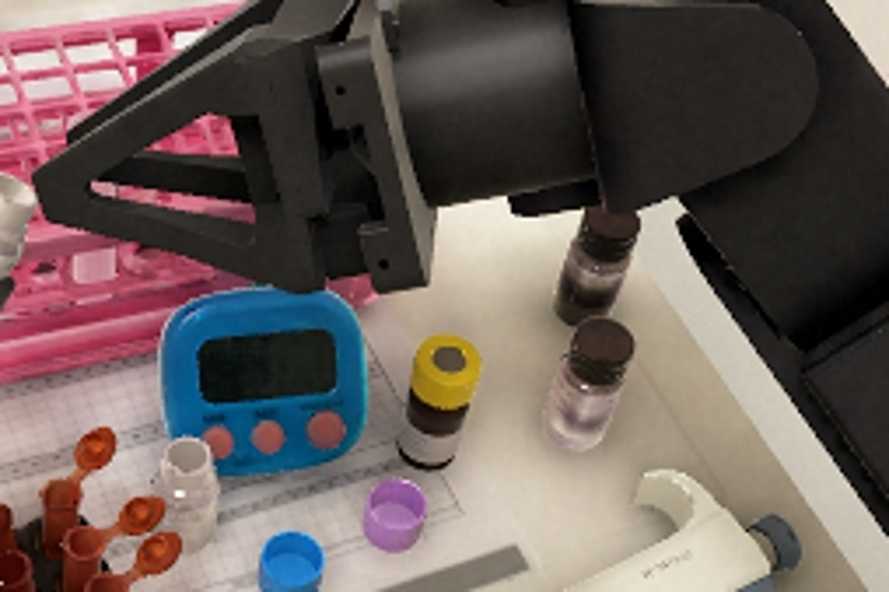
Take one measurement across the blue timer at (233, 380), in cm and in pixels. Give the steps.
Actual span ≈ 7.1 cm
Edges: (161, 380), (366, 380)
Span in pixels = 366 − 161 = 205 px
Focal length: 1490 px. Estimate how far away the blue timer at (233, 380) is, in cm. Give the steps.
Distance = focal length × actual span / span in pixels = 1490 × 7.1 / 205 = 51.6 cm
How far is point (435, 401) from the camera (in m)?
0.501
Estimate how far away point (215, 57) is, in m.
0.366
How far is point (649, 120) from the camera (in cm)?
35.7
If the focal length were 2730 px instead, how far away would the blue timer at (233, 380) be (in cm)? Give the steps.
Distance = focal length × actual span / span in pixels = 2730 × 7.1 / 205 = 94.6 cm
